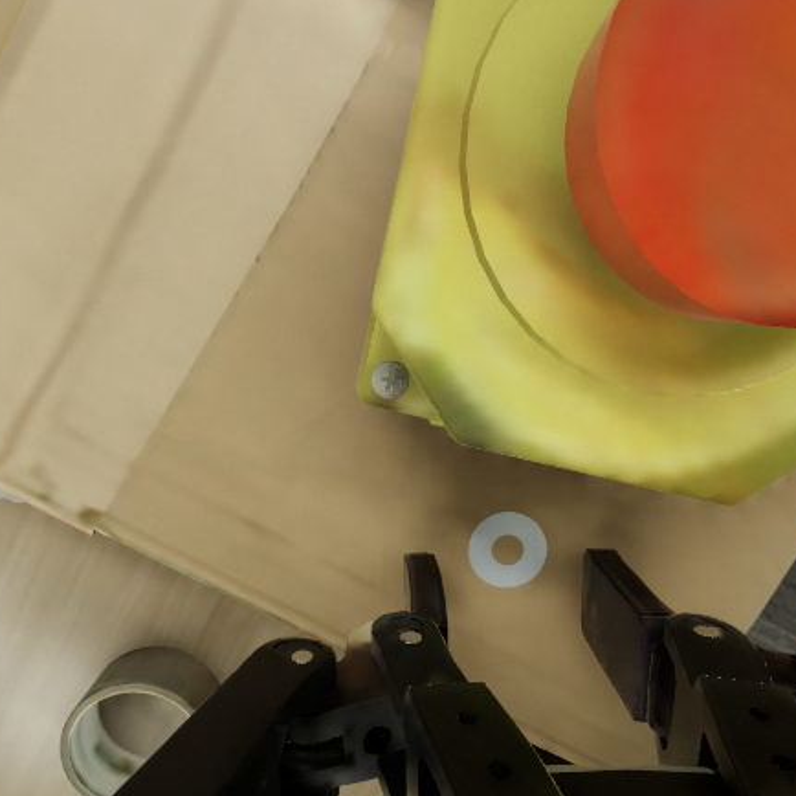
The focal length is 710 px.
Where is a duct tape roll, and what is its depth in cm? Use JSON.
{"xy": [158, 666], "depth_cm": 42.8}
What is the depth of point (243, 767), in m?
0.094
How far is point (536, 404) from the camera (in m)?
0.097
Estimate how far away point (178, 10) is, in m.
0.153
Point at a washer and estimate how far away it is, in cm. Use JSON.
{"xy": [510, 525], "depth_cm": 17.0}
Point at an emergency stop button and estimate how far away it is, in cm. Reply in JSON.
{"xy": [749, 110], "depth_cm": 6.5}
